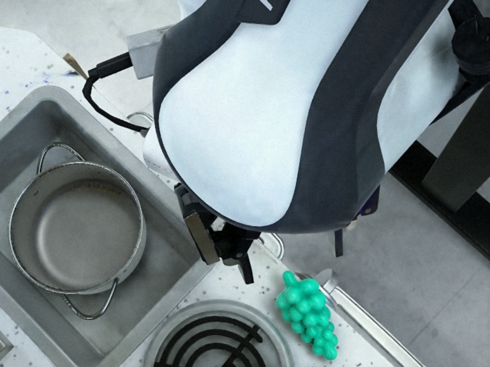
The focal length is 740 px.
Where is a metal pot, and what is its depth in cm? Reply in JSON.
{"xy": [58, 217], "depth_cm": 77.2}
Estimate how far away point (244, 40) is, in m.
0.23
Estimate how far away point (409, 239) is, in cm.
124.4
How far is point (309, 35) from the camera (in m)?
0.21
